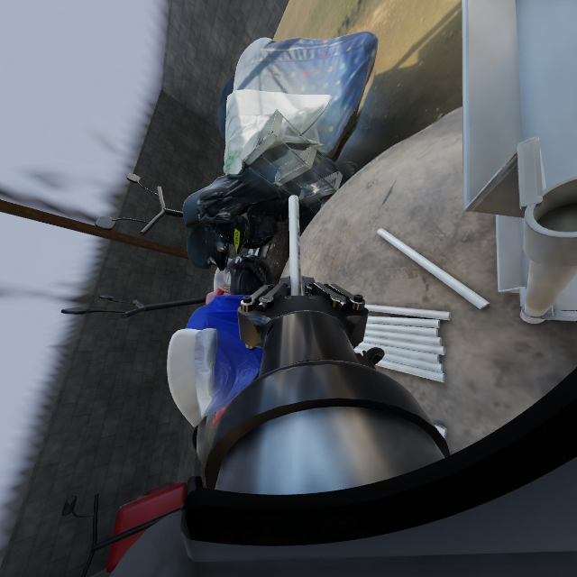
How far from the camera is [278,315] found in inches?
4.66

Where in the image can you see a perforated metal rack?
(326,184)

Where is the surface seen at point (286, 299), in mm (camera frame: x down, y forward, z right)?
(9, 141, -2)

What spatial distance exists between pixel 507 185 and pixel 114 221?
58.33 inches

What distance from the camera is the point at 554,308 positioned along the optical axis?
0.226 metres

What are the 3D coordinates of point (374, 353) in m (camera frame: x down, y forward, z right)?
(0.040, 0.110, 0.053)

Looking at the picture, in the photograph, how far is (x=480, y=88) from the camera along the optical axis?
4.16 inches

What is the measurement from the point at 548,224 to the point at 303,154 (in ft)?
4.135

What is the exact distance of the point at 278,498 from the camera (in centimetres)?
1.2

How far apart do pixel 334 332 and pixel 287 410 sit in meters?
0.049

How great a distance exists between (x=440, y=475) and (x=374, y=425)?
32 mm

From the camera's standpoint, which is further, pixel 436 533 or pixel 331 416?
pixel 331 416

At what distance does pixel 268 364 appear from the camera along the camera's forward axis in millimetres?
73

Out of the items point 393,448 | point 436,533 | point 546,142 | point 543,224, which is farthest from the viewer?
point 546,142

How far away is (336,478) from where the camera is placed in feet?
0.096

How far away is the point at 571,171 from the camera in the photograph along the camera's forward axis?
90mm

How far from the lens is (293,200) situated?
0.251 m

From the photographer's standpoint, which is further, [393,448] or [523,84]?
[523,84]
